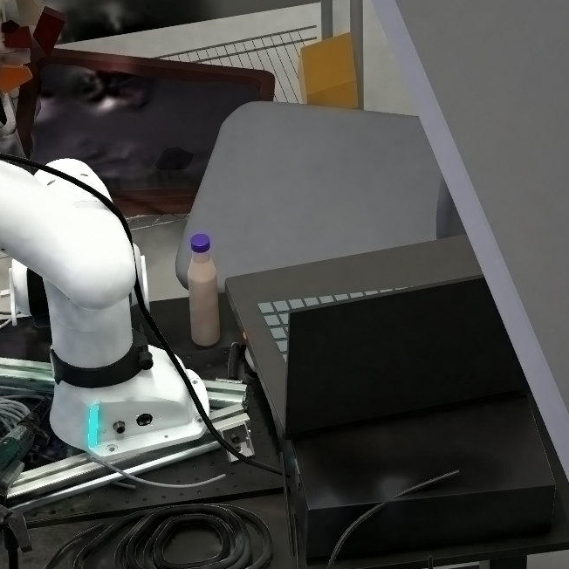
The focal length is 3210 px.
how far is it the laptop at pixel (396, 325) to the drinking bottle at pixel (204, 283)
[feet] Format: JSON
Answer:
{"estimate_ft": 1.4}
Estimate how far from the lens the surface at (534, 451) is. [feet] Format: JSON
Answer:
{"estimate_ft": 14.4}
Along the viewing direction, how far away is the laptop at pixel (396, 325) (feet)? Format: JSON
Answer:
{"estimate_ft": 14.1}
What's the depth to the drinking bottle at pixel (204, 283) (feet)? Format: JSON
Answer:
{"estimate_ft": 15.2}
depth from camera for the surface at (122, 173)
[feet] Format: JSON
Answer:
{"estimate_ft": 19.2}
